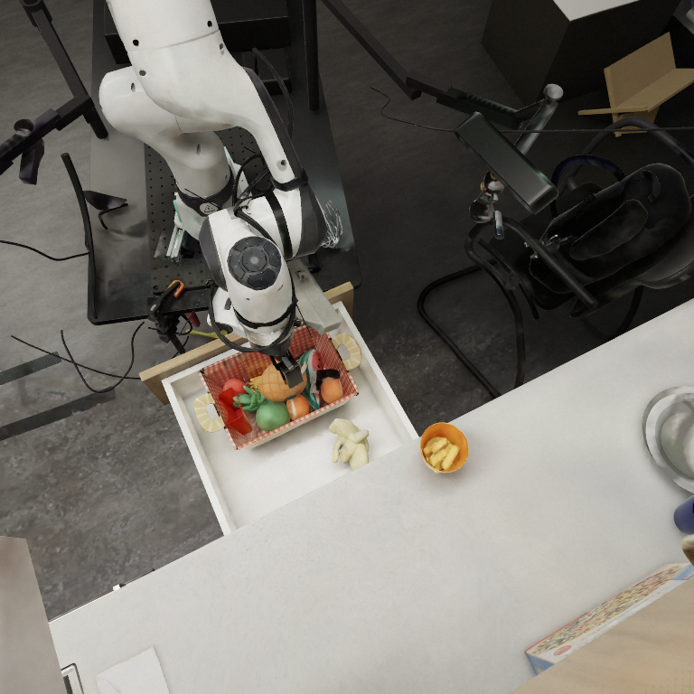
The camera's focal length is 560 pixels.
The camera depth at the red container at (x=241, y=417) is 105.1 cm.
The distance between the lens and the spot at (x=562, y=476) is 95.9 cm.
Measured in 3D, the distance from the pale yellow toy at (x=358, y=455) to the spot at (x=164, y=639) is 44.6 cm.
